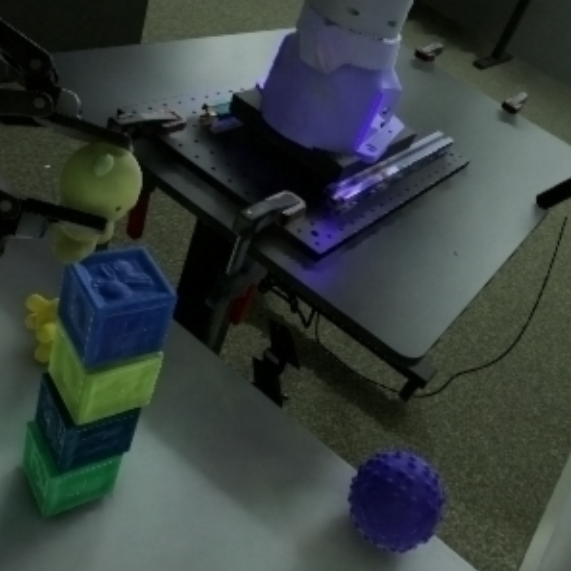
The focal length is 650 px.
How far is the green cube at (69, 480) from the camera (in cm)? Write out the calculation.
Real size: about 6.9 cm
Edge pixels: (23, 462), (105, 494)
Size in the image = sqrt((105 - 23)^2 + (494 - 462)^2) = 88 px
Distance from the camera = focal length * real size / size in the image = 650 * 6.9 / 88 = 51.0 cm
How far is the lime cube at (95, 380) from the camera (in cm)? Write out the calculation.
Real size: about 7.3 cm
Edge pixels: (50, 366), (149, 398)
Size in the image = sqrt((149 - 50)^2 + (398 - 366)^2) = 104 px
Distance from the camera = focal length * real size / size in the image = 650 * 7.3 / 104 = 45.6 cm
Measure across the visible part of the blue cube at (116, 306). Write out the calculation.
Real size: about 7.4 cm
Edge pixels: (103, 252), (130, 359)
Size in the image = sqrt((130 - 103)^2 + (359 - 252)^2) = 110 px
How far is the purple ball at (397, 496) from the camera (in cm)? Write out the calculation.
Real size: about 7.9 cm
Edge pixels: (397, 451), (397, 549)
Size in the image = 549 - 451 = 98 px
Distance from the camera = focal length * real size / size in the image = 650 * 7.9 / 98 = 52.4 cm
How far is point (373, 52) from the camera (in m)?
0.72
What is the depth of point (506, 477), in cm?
159.1
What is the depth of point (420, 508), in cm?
54.2
